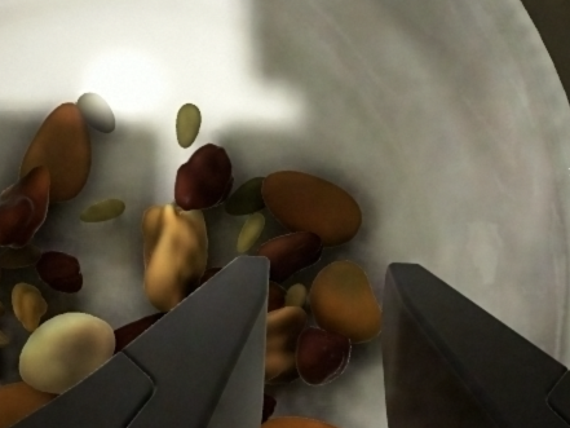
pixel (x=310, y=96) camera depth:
17.2 centimetres
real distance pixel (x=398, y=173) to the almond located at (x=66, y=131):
6.8 centimetres
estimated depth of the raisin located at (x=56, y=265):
17.1 centimetres
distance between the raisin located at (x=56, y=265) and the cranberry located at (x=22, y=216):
1.3 centimetres
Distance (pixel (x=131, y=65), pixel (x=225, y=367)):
11.3 centimetres
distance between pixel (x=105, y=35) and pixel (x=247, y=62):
2.9 centimetres
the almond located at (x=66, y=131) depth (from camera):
17.3 centimetres
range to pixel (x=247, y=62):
17.4 centimetres
